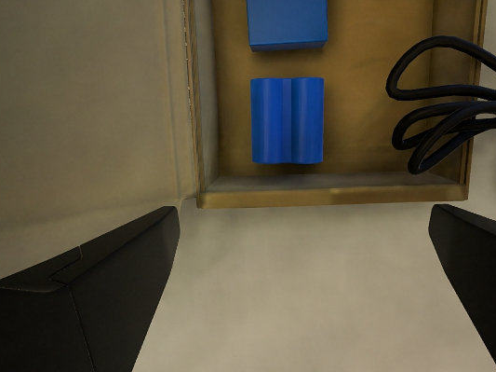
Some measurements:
Work out how much the end effector should move sideways and vertically to point at the small blue block at (290, 116).
[A] left by 0.2 centimeters, down by 2.1 centimeters
[B] left by 0.2 centimeters, up by 2.1 centimeters
Answer: [B]
gap between jaw tips and point (40, 179)?
[A] 19.1 centimeters
[B] 13.1 centimeters
[C] 9.0 centimeters
Answer: [C]
State the lateral offset of point (484, 8) with respect to the gripper tips.
[A] left by 7.4 centimeters
[B] right by 7.4 centimeters
Answer: [B]
Side offset from my fingertips to point (230, 158)?
[A] left by 3.5 centimeters
[B] right by 3.5 centimeters
Answer: [A]
Moving forward 4.6 centimeters along where it's aimed, does the hand stay short of point (230, 158)?
[A] Yes
[B] No
Answer: [A]
Let me know the depth of point (484, 8).
[A] 14.0 centimeters
[B] 2.9 centimeters
[C] 8.3 centimeters
[D] 4.9 centimeters
Answer: [A]
